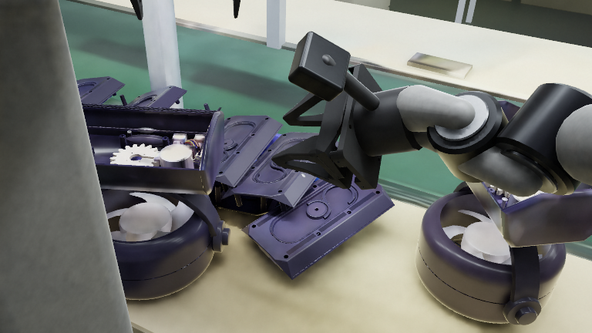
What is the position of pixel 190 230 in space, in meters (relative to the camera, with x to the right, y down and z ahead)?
(-0.116, 0.070, 0.594)

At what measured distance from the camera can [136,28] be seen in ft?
4.284

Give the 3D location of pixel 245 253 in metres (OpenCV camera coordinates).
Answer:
(-0.063, 0.110, 0.673)

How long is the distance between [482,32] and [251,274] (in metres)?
0.992

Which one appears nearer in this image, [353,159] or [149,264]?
[353,159]

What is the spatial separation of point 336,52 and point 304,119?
0.432 ft

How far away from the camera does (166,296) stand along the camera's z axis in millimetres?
613

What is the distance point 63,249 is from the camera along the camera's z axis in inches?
9.96

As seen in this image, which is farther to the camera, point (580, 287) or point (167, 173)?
point (580, 287)

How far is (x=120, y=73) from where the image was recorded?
1096 millimetres

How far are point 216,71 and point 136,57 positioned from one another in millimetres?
191

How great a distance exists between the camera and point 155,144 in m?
0.605

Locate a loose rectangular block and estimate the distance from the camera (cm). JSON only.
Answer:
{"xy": [453, 71], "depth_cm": 112.6}

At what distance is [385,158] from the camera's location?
2.831ft

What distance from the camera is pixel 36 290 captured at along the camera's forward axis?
0.245 meters

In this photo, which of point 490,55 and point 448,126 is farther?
point 490,55

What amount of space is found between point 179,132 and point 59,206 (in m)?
0.376

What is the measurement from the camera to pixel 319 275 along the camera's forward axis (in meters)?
0.646
